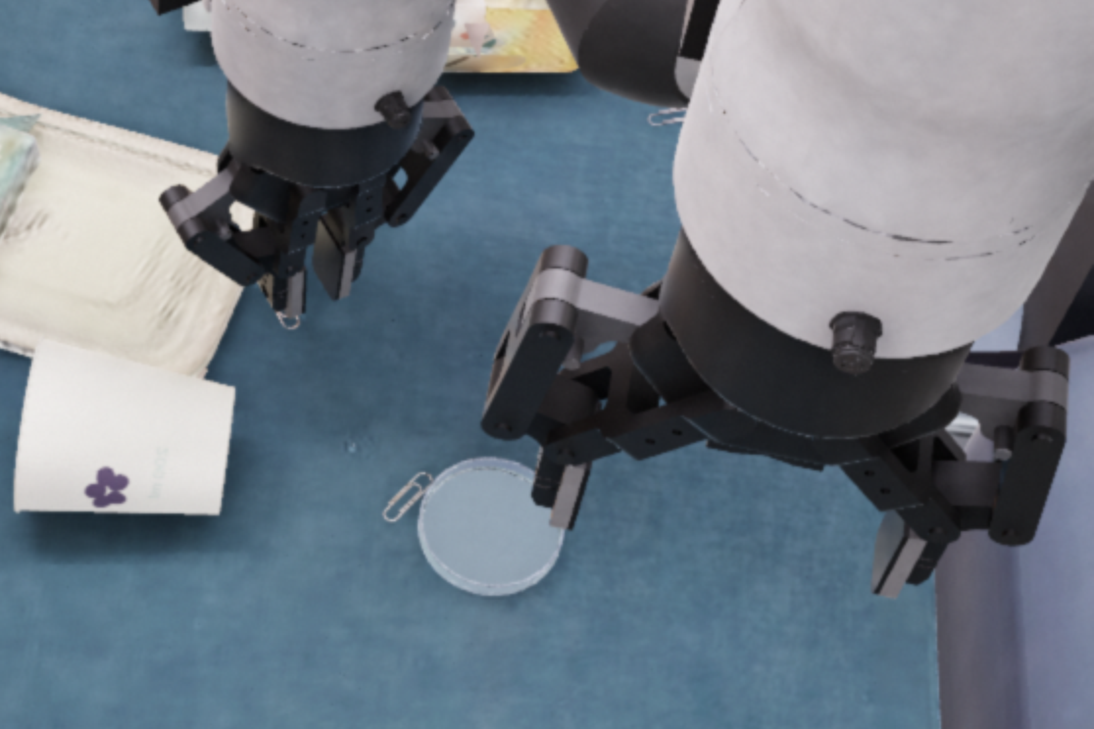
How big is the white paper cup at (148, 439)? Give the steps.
Physical span ~ 8.1 cm
Edge pixels: (21, 423), (227, 449)
Apparent span = sqrt((227 - 21)**2 + (449 - 423)**2) = 208 px
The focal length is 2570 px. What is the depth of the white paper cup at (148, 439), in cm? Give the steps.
Depth = focal length * physical span / apparent span = 2570 * 8.1 / 208 = 100.1 cm
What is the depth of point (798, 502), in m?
1.089
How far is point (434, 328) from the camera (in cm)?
111.7
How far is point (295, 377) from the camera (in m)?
1.097
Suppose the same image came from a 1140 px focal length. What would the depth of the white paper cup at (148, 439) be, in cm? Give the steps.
Depth = focal length * physical span / apparent span = 1140 * 8.1 / 208 = 44.4 cm
